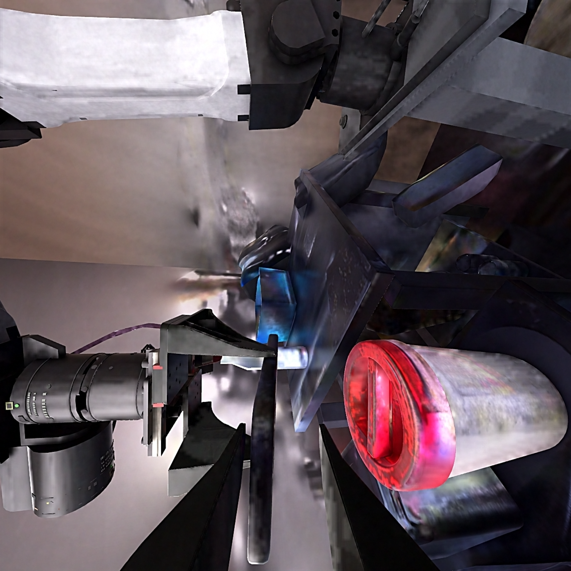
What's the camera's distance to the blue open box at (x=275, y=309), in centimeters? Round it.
approx. 73 cm
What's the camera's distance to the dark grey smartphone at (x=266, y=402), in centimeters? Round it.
approx. 11 cm
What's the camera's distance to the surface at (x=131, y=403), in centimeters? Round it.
approx. 19 cm
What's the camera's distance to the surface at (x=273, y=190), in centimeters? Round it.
approx. 134 cm
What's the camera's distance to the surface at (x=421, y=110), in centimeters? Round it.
approx. 26 cm
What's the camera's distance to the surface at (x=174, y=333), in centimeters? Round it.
approx. 17 cm
